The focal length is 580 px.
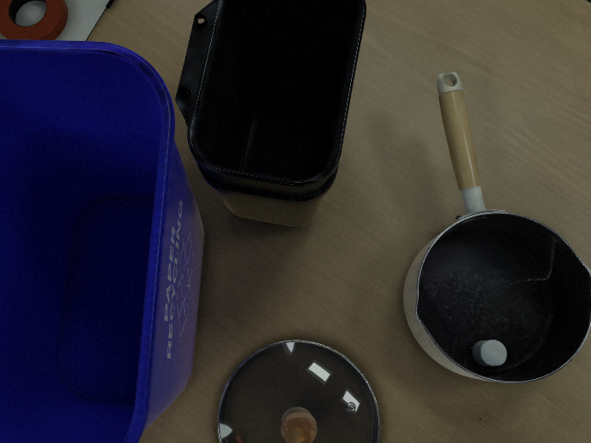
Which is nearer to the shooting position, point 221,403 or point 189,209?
point 189,209

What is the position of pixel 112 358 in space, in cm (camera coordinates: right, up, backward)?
(-20.4, -15.3, -62.2)

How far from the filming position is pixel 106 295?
63.8cm

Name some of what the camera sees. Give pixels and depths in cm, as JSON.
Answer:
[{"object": "black landfill bin", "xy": [241, 72], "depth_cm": 61.0}, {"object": "white saucepan", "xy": [502, 262], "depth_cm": 65.1}, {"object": "blue paper recycling bin", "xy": [58, 305], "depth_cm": 62.0}, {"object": "red tape roll", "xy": [60, 13], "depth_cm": 70.0}, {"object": "clear glass pot lid", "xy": [303, 405], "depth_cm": 59.2}, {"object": "small white cylinder", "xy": [493, 350], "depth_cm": 60.3}]

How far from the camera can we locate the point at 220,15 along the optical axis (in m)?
0.489

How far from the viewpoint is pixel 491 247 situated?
655 millimetres

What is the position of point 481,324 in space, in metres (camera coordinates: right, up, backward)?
(0.198, -0.111, -0.636)

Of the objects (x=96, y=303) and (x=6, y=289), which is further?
(x=96, y=303)

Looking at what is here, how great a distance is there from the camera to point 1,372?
508 millimetres

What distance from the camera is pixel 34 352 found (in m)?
0.570

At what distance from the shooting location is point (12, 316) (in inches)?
20.82

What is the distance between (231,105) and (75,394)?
0.356 metres

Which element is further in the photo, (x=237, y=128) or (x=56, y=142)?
(x=237, y=128)

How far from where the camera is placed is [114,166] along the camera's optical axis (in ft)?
1.894

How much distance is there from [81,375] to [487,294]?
0.453 m

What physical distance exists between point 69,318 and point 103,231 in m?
0.106

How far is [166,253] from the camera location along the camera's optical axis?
0.401 metres

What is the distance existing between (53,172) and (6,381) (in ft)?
0.682
